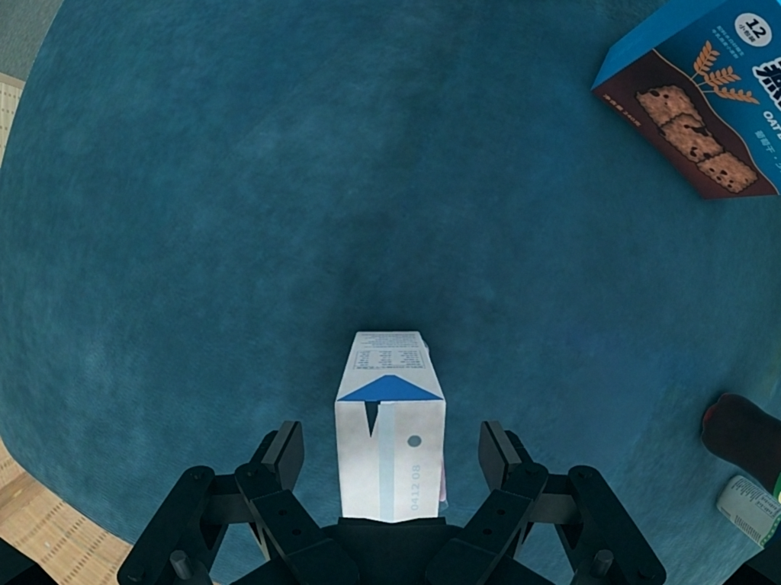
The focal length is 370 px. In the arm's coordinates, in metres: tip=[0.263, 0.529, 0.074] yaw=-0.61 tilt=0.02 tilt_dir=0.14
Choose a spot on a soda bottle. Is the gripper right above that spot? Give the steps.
Soda bottle: pixel (736, 430)
Where the gripper would land: (389, 376)
Gap right in the picture ~ 0.299 m
Gap up in the picture ~ -0.058 m
Picture right, in the arm's axes = (cos(yaw), sin(yaw)) = (cos(-0.61), sin(-0.61)) = (0.820, -0.573)
Picture up, in the arm's axes = (-sin(yaw), cos(yaw)) = (0.573, 0.820)
Move = gap right * picture right + gap up * picture up = 0.299 * (0.820, -0.573) + (-0.058) * (0.573, 0.820) = (0.212, -0.219) m
New position = tip + move = (0.263, 0.529) + (0.212, -0.219) = (0.475, 0.310) m
Length of the move = sqrt(0.212**2 + (-0.219)**2) = 0.305 m
Lined up (within 0.02 m)? 0.305 >= 0.02, so no
